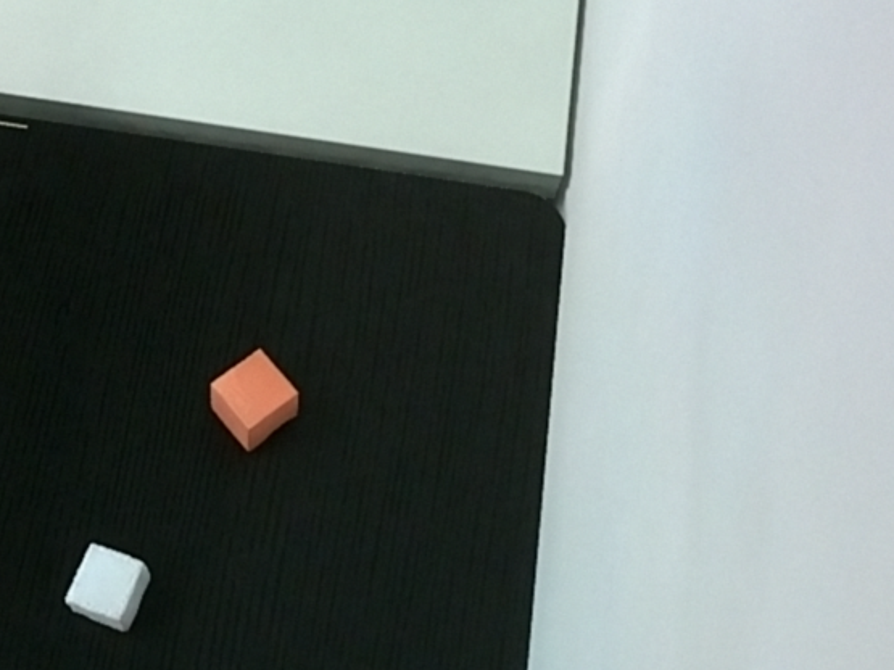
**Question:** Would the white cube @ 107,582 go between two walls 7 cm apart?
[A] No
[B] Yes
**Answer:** [B] Yes

